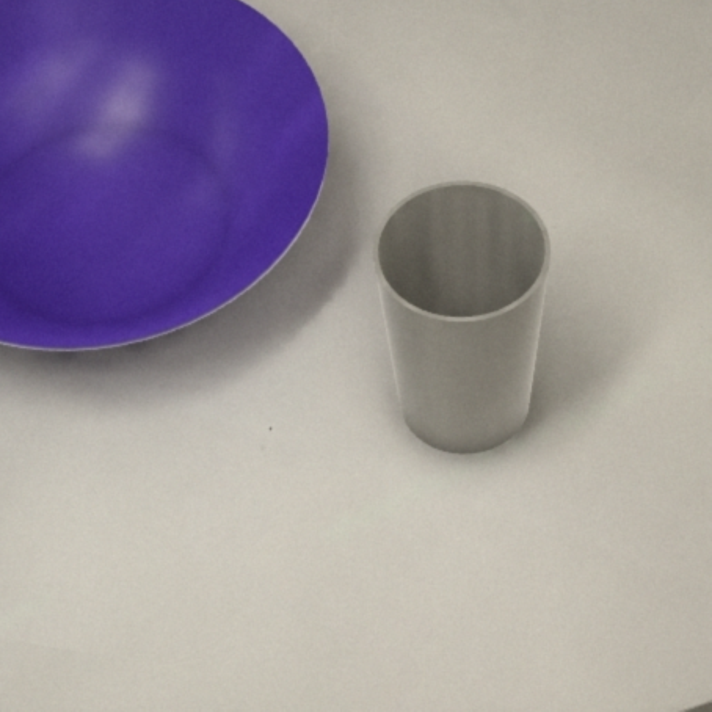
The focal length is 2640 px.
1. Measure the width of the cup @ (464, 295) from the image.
2.3 in.
